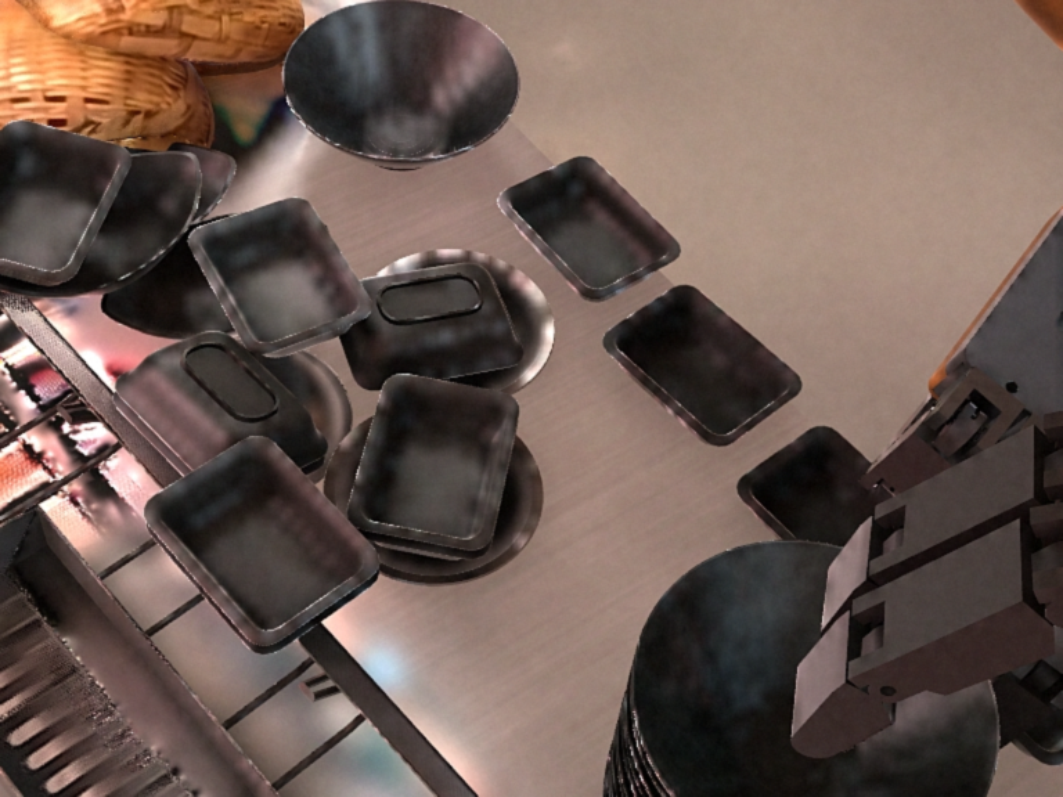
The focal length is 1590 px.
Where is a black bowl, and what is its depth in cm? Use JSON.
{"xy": [444, 75], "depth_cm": 95.5}
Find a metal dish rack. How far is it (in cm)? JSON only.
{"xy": [426, 760], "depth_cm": 67.4}
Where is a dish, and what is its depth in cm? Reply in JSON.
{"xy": [584, 197], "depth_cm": 92.0}
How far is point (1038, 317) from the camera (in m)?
0.641
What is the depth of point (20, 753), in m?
0.684
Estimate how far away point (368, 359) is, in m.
0.804
